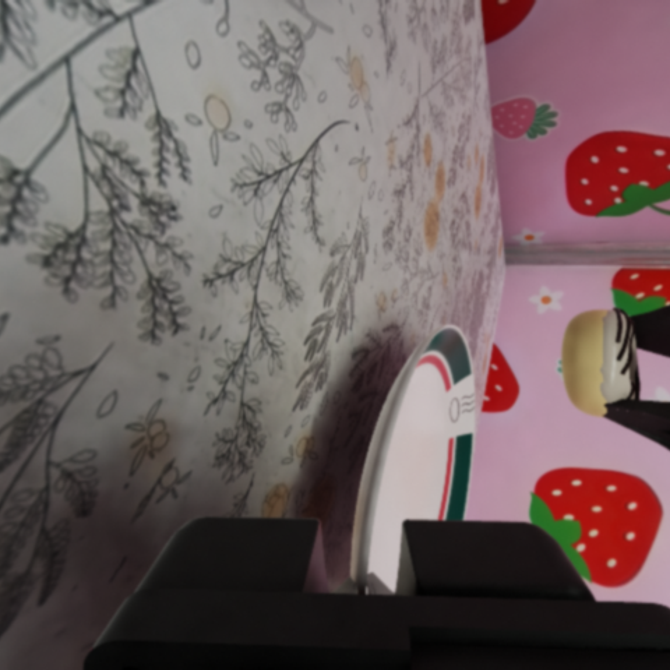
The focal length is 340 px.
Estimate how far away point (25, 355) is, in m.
0.069
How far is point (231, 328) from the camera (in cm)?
11.3
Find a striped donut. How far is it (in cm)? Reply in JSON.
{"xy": [598, 378], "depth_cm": 19.5}
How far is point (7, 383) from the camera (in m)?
0.067
